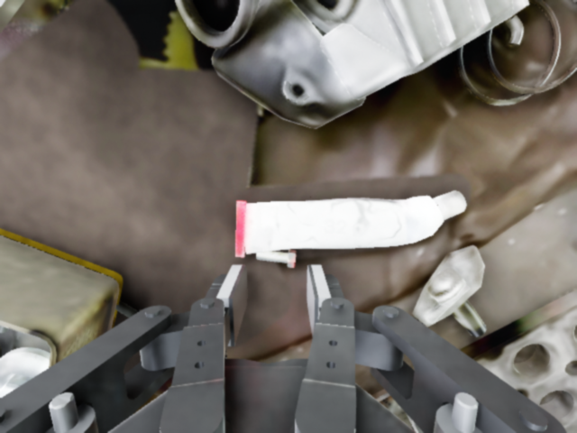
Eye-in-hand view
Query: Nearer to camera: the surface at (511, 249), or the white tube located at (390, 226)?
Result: white tube located at (390, 226)
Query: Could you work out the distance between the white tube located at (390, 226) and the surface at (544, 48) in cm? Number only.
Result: 11
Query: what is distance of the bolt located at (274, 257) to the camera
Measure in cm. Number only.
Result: 16
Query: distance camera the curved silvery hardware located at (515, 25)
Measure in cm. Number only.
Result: 14
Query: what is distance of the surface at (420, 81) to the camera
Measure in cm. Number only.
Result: 15
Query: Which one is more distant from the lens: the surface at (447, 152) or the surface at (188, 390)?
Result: surface at (447, 152)
